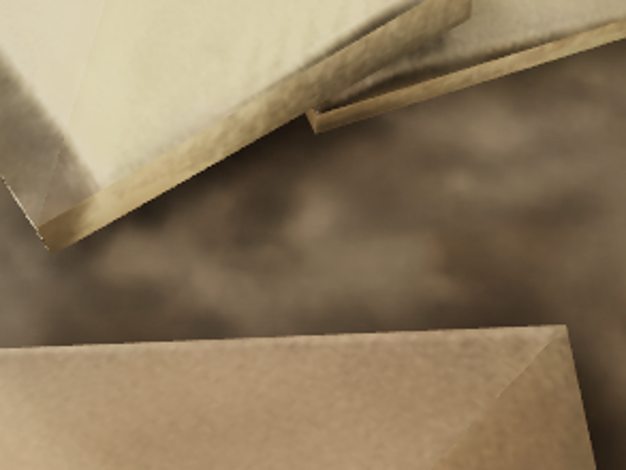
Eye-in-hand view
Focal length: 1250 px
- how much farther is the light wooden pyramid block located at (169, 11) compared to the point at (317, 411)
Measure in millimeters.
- 22 mm
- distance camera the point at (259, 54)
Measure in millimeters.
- 153 mm
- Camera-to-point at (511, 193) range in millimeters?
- 161 mm
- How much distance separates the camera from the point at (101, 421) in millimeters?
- 133 mm
